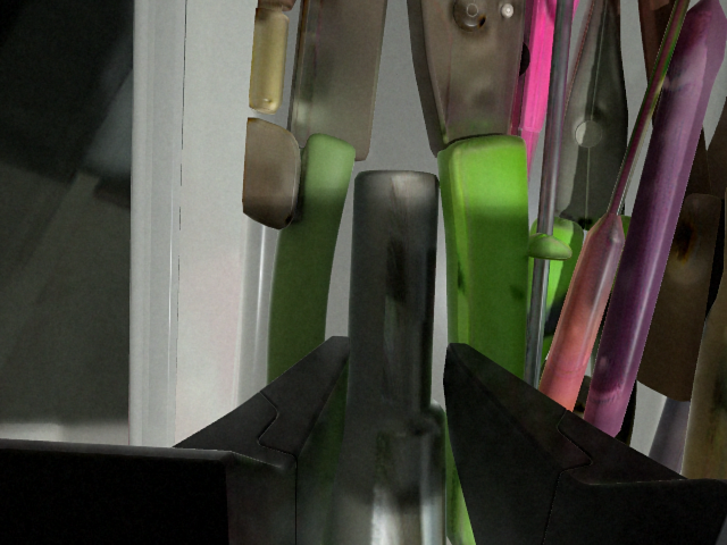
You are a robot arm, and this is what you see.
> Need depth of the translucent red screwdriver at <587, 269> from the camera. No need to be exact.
Maybe 5 inches.
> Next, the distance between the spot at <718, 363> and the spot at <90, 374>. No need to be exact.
6 inches or so.
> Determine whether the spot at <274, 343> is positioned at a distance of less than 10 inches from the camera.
yes
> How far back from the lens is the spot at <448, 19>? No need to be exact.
Estimated at 4 inches.
